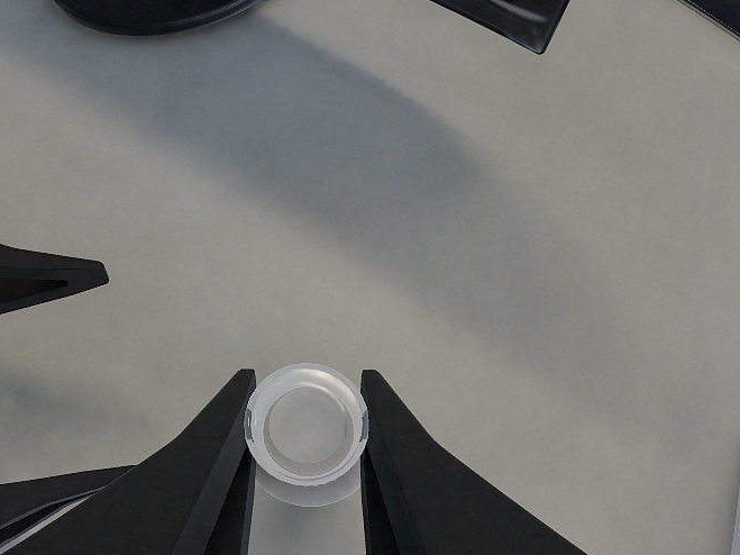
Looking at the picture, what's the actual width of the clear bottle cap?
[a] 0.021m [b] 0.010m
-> [a]
